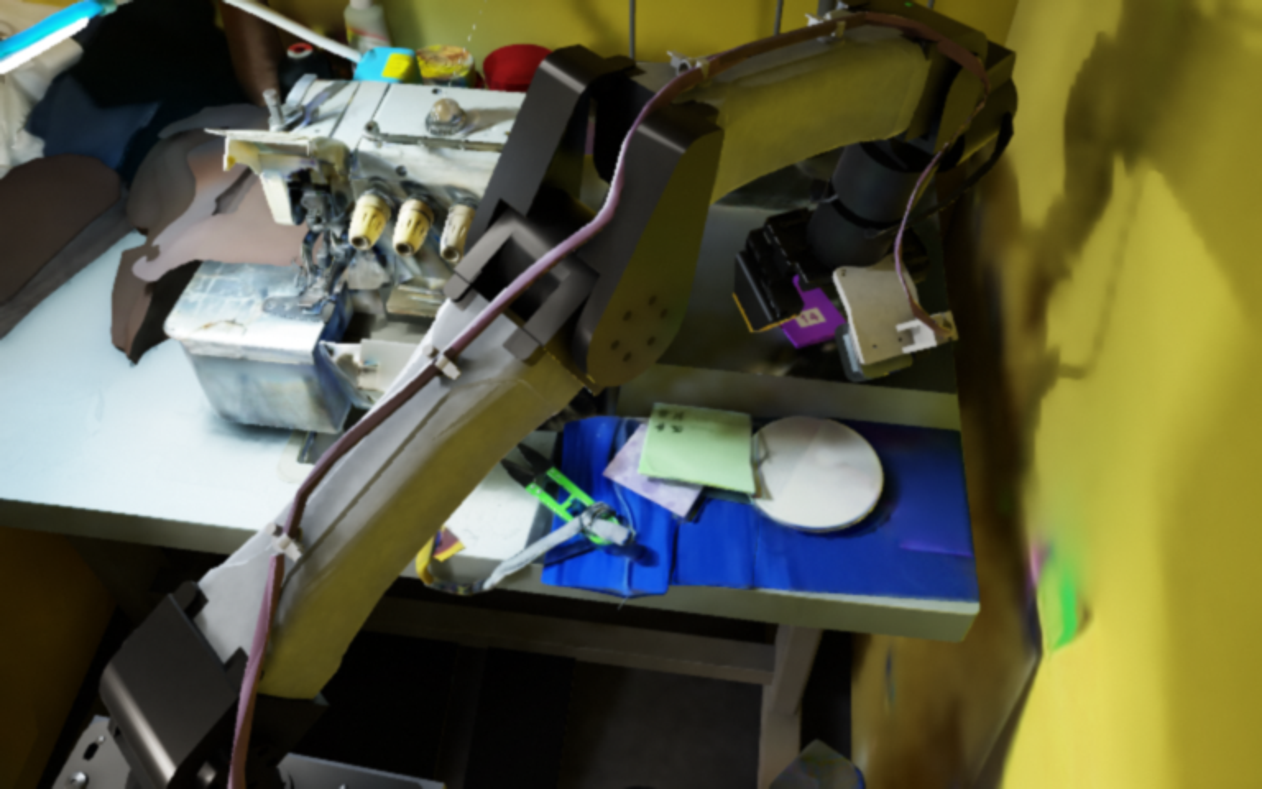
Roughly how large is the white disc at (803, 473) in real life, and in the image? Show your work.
True size ≈ 9.2 cm
Edges: (752, 470), (883, 478)
Apparent size = √((883 - 752)² + (478 - 470)²) = 131 px
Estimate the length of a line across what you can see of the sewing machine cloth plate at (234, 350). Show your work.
True size ≈ 11.6 cm
Edges: (251, 423), (269, 264)
Apparent size = √((269 - 251)² + (423 - 264)²) = 160 px
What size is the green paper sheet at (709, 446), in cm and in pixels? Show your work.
True size ≈ 7.5 cm
Edges: (646, 436), (750, 454)
Apparent size = √((750 - 646)² + (454 - 436)²) = 106 px
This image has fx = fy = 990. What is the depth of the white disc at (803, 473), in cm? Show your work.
Depth = focal length × true size / apparent size = 990 × 9.2 / 131 = 69.5 cm
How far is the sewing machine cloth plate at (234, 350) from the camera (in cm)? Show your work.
Depth = focal length × true size / apparent size = 990 × 11.6 / 160 = 71.8 cm
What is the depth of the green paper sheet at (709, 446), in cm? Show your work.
Depth = focal length × true size / apparent size = 990 × 7.5 / 106 = 70.0 cm
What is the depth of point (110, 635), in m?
1.43
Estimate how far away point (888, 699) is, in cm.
111.7
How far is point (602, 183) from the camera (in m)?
0.67
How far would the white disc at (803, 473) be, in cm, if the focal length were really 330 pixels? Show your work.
Depth = focal length × true size / apparent size = 330 × 9.2 / 131 = 23.2 cm
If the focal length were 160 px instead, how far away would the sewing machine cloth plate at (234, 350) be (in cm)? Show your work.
Depth = focal length × true size / apparent size = 160 × 11.6 / 160 = 11.6 cm
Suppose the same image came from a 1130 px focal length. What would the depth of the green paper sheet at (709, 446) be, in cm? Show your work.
Depth = focal length × true size / apparent size = 1130 × 7.5 / 106 = 80.0 cm
